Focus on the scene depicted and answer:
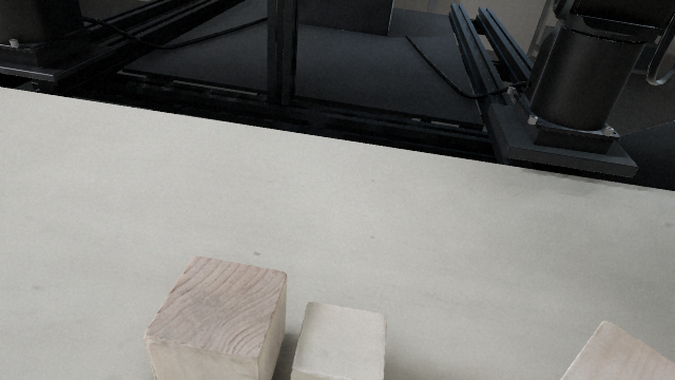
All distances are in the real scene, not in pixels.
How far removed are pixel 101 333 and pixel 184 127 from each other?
0.24 meters

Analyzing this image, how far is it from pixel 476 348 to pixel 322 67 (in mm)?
505

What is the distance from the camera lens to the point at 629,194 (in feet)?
1.32

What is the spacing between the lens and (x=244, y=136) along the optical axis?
419mm

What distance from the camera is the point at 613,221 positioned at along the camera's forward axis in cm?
36.3

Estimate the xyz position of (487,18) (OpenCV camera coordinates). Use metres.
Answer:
(0.352, -0.401, 0.968)

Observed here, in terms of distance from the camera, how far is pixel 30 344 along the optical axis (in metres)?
0.22

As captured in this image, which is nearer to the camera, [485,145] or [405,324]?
[405,324]

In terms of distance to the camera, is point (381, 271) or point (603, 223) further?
point (603, 223)

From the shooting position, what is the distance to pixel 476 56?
2.281 ft

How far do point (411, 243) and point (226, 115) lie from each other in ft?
1.08

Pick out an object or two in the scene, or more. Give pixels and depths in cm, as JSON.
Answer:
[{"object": "grey brown wooden cube", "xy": [217, 316], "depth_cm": 18.2}, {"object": "black cable", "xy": [478, 97], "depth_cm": 56.9}]

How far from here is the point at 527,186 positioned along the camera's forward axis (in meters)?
0.40

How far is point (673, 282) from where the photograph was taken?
30.6cm

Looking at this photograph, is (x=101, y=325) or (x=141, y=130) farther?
(x=141, y=130)

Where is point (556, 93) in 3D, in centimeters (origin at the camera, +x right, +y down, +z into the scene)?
(20.8, -9.2, 39.4)

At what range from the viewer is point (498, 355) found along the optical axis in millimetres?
239

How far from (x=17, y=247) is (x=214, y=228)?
0.404ft
